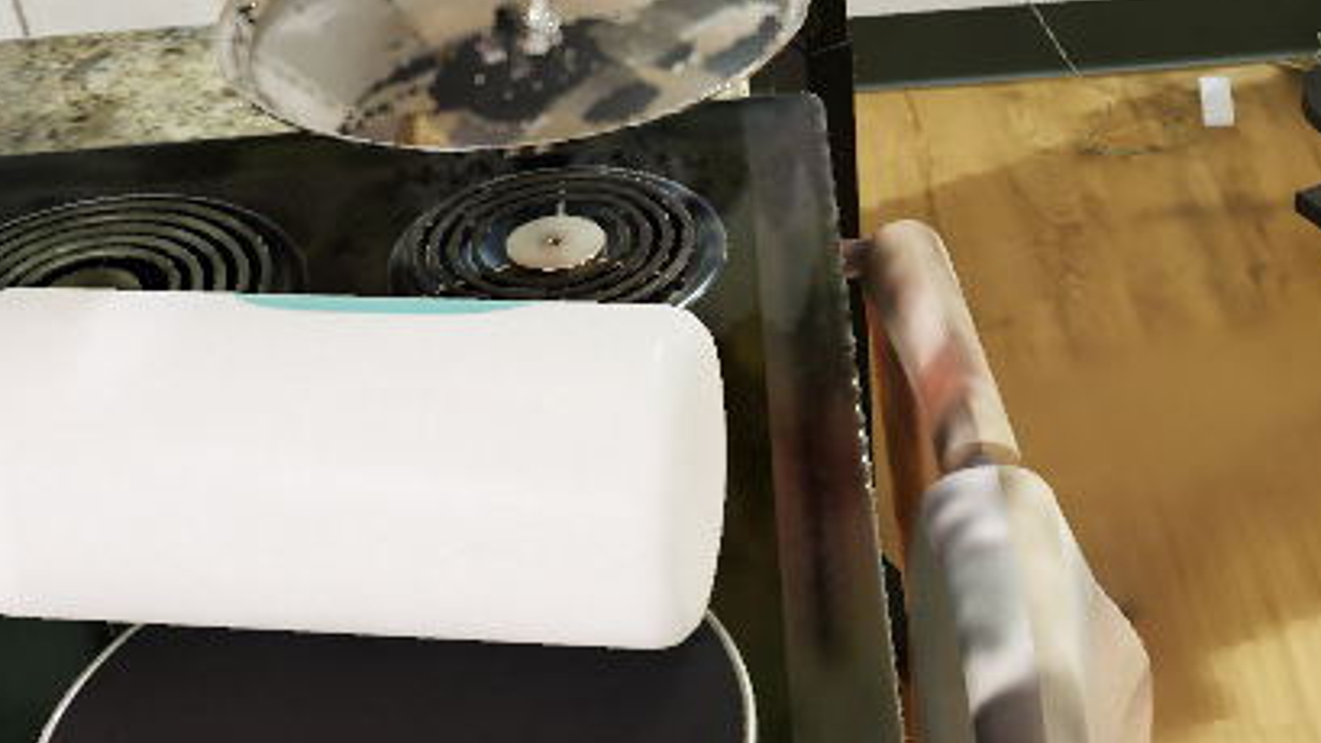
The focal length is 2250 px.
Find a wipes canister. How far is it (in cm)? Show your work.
Location: (599, 486)
Edges: (316, 629), (325, 297)
Size in the image = sqrt((325 - 316)^2 + (629 - 297)^2) = 332 px
Real size ≈ 11.9 cm
Depth = focal length * real size / size in the image = 2250 * 11.9 / 332 = 80.6 cm
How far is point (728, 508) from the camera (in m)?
0.985
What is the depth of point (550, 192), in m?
1.186
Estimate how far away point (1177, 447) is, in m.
2.512
